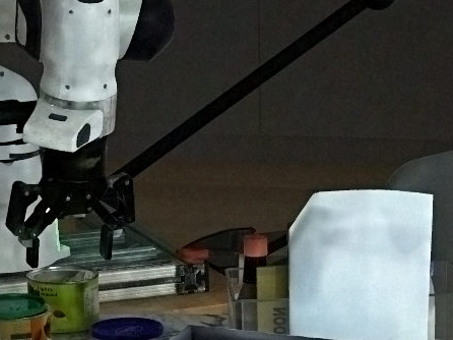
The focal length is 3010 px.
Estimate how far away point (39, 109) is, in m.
3.380
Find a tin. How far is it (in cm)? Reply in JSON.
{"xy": [0, 337], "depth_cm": 334.6}
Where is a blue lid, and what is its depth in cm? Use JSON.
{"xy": [130, 326], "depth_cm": 352.5}
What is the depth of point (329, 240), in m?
3.111
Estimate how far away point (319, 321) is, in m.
3.129
